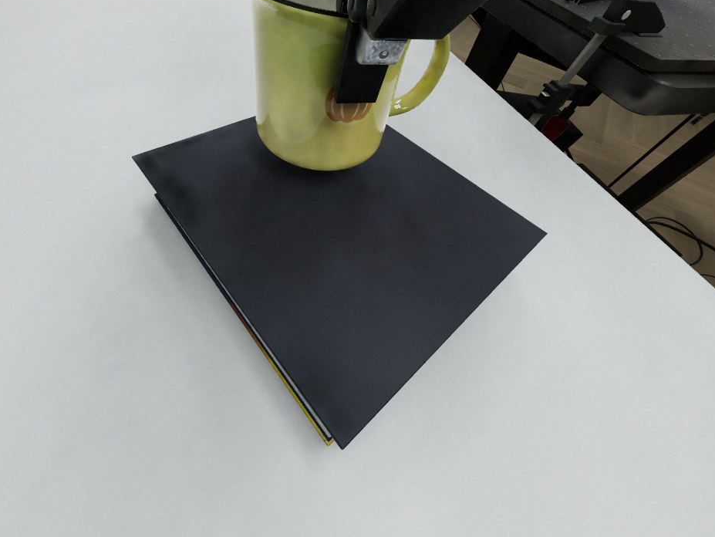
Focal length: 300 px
Question: So which is further, the surface at (677,13) or the dark blue book near (355,289)?
Options: the dark blue book near (355,289) | the surface at (677,13)
Answer: the surface at (677,13)

Question: So which is further, the surface at (562,387) or the surface at (560,136)?
Options: the surface at (562,387) | the surface at (560,136)
Answer: the surface at (560,136)

Question: So which is further, the surface at (283,150) or the surface at (649,335)?
Options: the surface at (649,335) | the surface at (283,150)
Answer: the surface at (649,335)

Question: Checking: how far is the surface at (402,484) from my camera right now?
Options: 0.17 m | 0.09 m | 0.34 m | 0.66 m
Answer: 0.17 m

Question: Find the distance between the surface at (116,403) and the camera.
Options: 0.11 m | 0.15 m
Answer: 0.15 m

